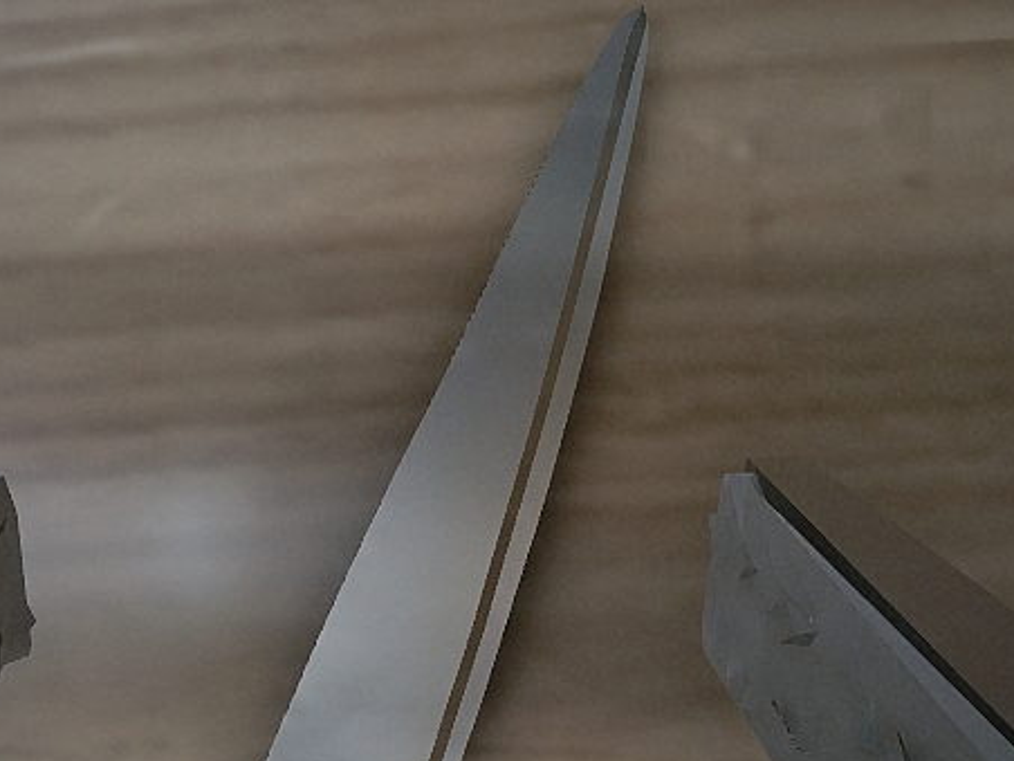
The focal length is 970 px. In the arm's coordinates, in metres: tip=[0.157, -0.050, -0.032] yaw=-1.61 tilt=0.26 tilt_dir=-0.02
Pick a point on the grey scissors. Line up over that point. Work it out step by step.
Grey scissors: pixel (512, 393)
Spot straight below the gripper: (373, 496)
Error right in the image ~ 0.015 m
Error up in the image ~ 0.011 m
Image right, in the arm's axes = (cos(yaw), sin(yaw)) = (cos(-1.61), sin(-1.61)) = (-0.039, -0.999)
Image up, in the arm's axes = (-sin(yaw), cos(yaw)) = (0.999, -0.039)
Move = error right * image right + error up * image up = 0.015 * (-0.039, -0.999) + 0.011 * (0.999, -0.039) = (0.010, -0.015) m
New position = tip + move = (0.157, -0.050) + (0.010, -0.015) = (0.167, -0.065) m
Distance to move = sqrt(0.010**2 + (-0.015)**2) = 0.018 m
Lined up before moving (within 0.02 m)? 0.018 < 0.02, so yes
